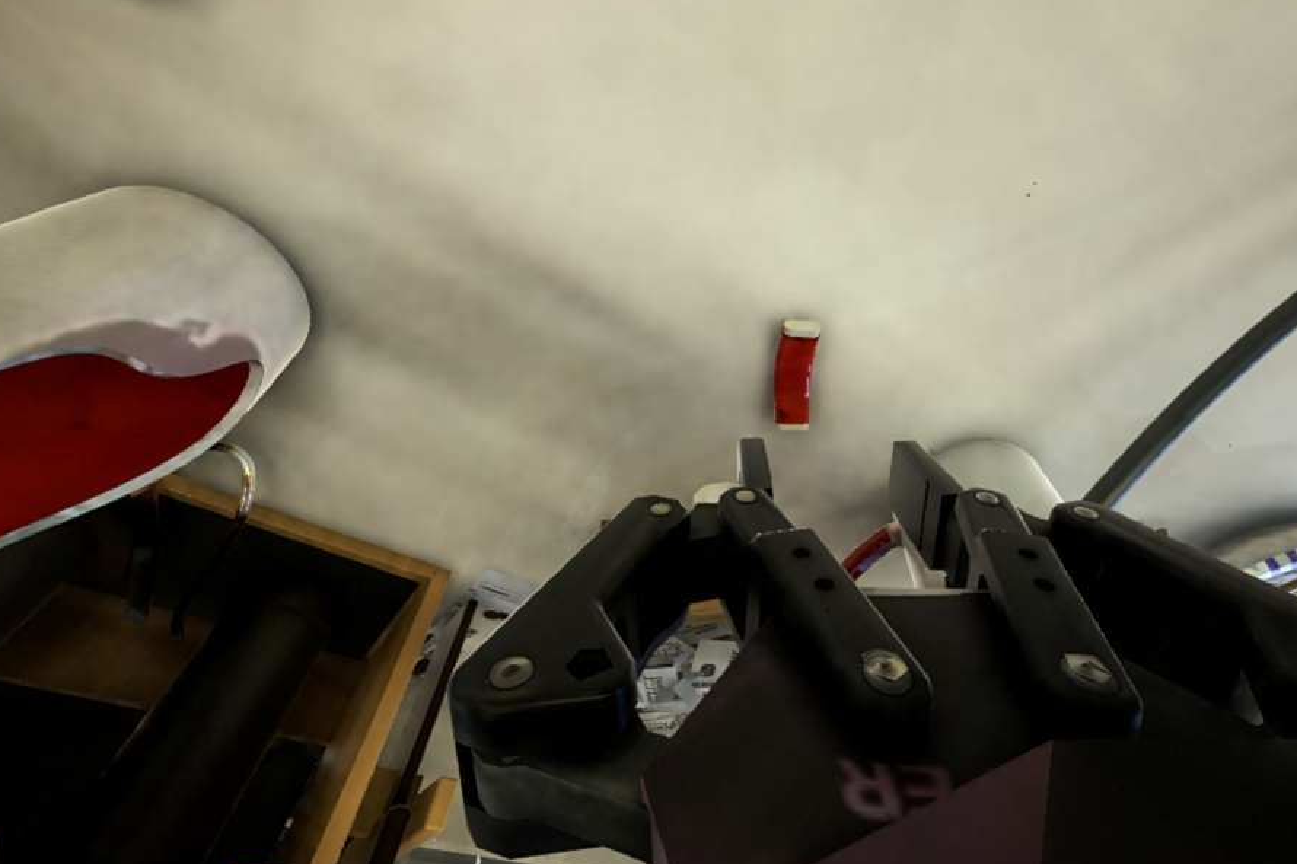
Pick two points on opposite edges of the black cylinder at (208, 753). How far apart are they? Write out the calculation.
True size ≈ 5.5 cm
Endpoints: (150, 710), (248, 783)
Size in pixels = √((248 - 150)² + (783 - 710)²) = 122 px
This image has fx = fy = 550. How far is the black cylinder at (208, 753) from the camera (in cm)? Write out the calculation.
Depth = focal length × true size / size in pixels = 550 × 5.5 / 122 = 24.8 cm
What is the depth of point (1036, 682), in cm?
7.0
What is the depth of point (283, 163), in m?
0.188
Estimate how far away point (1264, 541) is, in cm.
31.2
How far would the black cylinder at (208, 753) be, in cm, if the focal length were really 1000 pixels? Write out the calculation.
Depth = focal length × true size / size in pixels = 1000 × 5.5 / 122 = 45.1 cm
